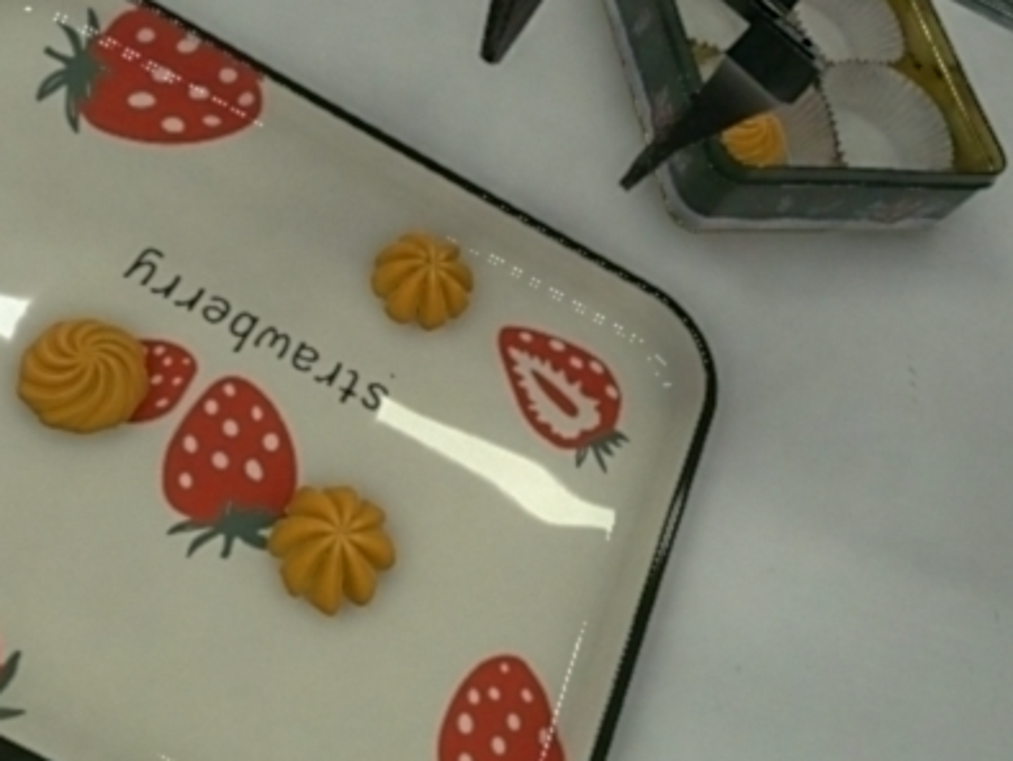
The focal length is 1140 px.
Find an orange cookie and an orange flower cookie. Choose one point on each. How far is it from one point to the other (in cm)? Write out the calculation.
Orange cookie: pixel (83, 358), depth ≈ 38.8 cm
Orange flower cookie: pixel (338, 561), depth ≈ 38.7 cm
Offset across the image ≈ 11.1 cm
Depth offset = 38.8 - 38.7 = 0.1 cm
Distance = √(offset across the image² + depth offset²) = √(11.1² + 0.1²) = 11.1 cm
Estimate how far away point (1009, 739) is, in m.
0.471
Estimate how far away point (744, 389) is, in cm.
51.2
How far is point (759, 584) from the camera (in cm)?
46.5
